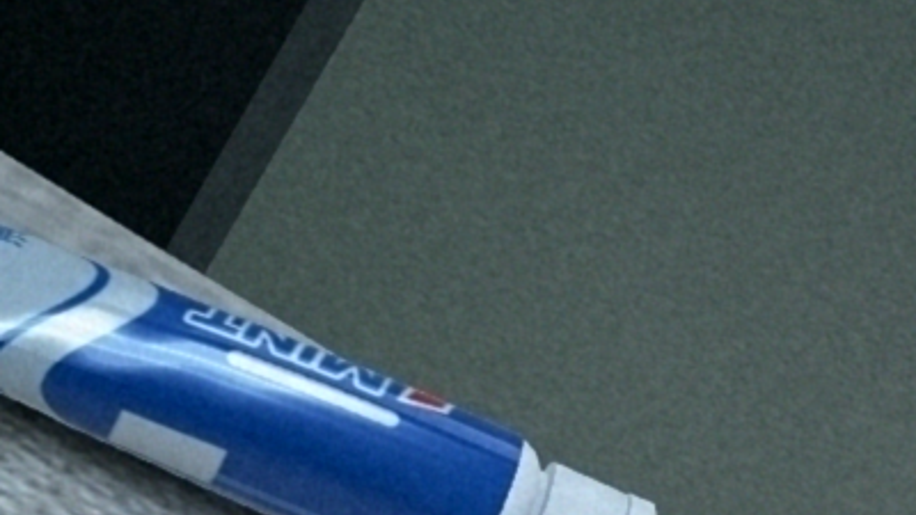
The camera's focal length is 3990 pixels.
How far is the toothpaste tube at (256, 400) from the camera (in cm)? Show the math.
Physical span ≈ 3.3 cm
Opposite edges: (217, 491), (285, 334)
Apparent span = √((285 - 217)² + (491 - 334)²) = 171 px
Depth = focal length · physical span / apparent span = 3990 · 3.3 / 171 = 77.0 cm
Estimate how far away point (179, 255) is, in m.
1.013
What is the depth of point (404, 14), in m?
2.275
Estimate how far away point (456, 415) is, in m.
0.763
